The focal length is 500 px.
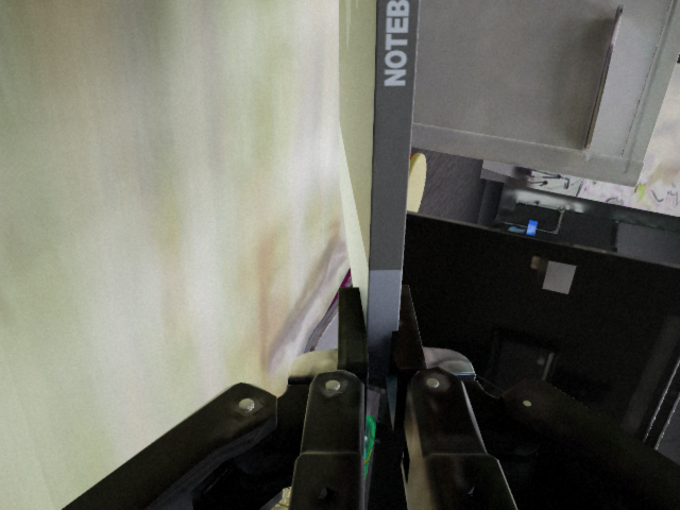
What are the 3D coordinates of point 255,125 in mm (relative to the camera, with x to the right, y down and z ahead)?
(-57, -87, 338)

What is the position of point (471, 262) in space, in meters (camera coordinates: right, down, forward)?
(0.416, 0.025, 1.599)

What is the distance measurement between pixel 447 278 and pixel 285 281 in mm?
1274

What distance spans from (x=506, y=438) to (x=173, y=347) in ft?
0.834

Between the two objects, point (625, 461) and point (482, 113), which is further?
point (482, 113)

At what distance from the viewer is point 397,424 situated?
12.4 centimetres

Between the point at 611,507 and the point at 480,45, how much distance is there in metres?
1.317

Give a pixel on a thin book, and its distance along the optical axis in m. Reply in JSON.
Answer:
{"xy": [378, 109], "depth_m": 0.102}

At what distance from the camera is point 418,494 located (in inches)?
3.80

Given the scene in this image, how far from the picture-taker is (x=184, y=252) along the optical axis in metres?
0.301

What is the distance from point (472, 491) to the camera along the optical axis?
8.0cm

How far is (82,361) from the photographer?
0.813ft

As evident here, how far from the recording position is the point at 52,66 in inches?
7.70

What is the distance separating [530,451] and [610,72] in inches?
50.54

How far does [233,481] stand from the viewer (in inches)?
4.46

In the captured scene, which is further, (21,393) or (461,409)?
(21,393)

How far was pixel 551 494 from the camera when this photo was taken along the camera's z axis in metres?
0.109

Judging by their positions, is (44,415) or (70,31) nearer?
(70,31)
